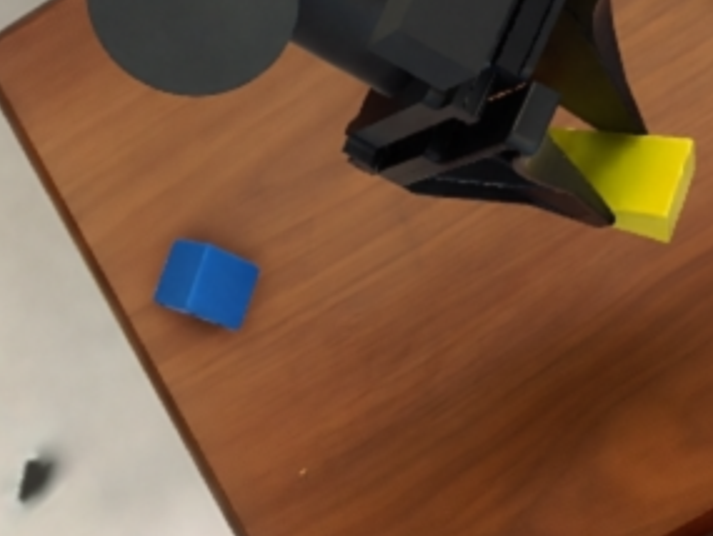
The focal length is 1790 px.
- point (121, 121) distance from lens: 31.1 inches
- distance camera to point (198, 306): 29.5 inches
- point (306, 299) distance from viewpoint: 29.9 inches
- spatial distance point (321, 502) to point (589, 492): 4.3 inches
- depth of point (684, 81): 29.6 inches
